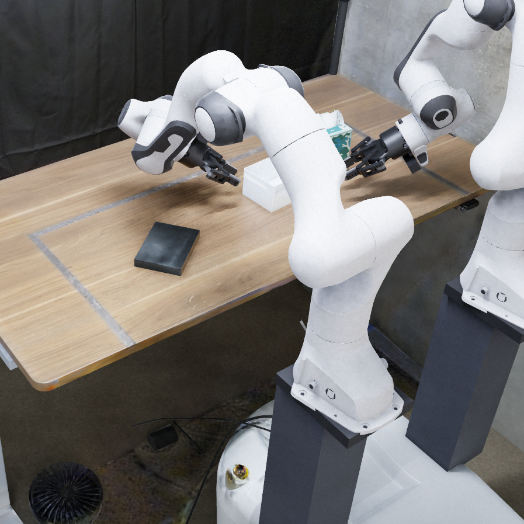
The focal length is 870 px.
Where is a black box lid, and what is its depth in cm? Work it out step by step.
Location: (170, 249)
Opposite edges: (143, 243), (192, 253)
Span in pixels = sqrt((192 - 143)**2 + (253 - 243)**2) = 50 px
Actual span ~ 11.9 cm
Distance = focal length * actual span / span in pixels = 870 * 11.9 / 50 = 207.1 cm
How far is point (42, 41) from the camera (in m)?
2.186
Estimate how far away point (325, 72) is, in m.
2.872
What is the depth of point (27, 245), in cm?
209.0
